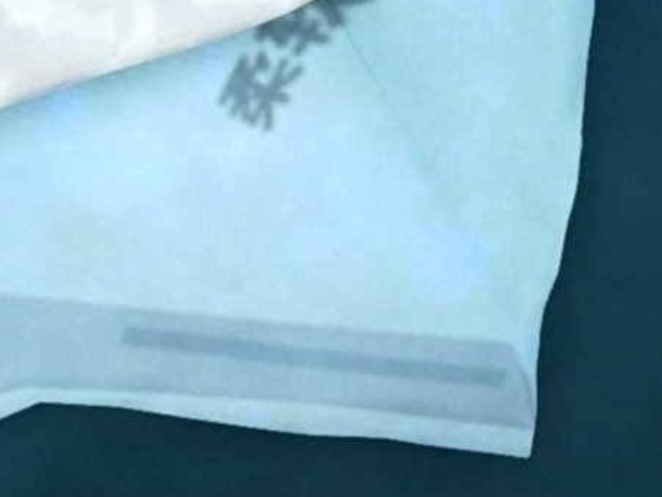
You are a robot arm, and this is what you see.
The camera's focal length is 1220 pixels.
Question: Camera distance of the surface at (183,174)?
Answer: 0.123 m.

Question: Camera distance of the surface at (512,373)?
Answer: 0.137 m.

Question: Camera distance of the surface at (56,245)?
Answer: 0.124 m.

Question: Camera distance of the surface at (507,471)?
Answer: 0.167 m.

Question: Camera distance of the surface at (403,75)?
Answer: 0.122 m.

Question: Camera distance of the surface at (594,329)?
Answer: 0.165 m.

